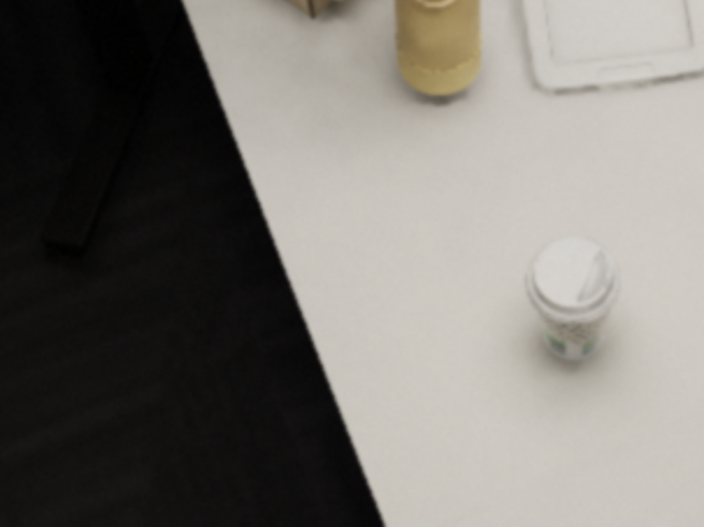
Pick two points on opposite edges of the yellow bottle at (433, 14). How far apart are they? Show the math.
Real size ≈ 8.9 cm
Edges: (395, 17), (480, 12)
Apparent size = √((480 - 395)² + (17 - 12)²) = 85 px
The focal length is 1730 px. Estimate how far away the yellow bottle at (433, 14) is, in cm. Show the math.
Distance = focal length · real size / apparent size = 1730 · 8.9 / 85 = 181.1 cm
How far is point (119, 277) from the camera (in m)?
2.639
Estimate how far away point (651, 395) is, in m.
1.697
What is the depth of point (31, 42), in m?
2.907
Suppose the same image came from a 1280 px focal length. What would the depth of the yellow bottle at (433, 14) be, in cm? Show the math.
Distance = focal length · real size / apparent size = 1280 · 8.9 / 85 = 134.0 cm
